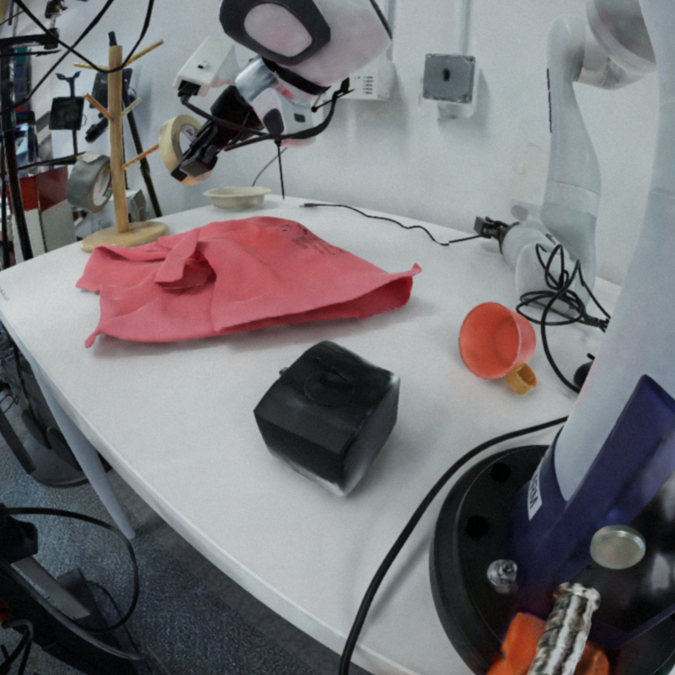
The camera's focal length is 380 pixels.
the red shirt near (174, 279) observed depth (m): 0.333
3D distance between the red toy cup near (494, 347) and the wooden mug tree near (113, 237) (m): 0.594
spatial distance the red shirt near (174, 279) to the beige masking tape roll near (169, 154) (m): 0.261
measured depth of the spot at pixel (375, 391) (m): 0.172
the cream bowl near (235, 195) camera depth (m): 0.743
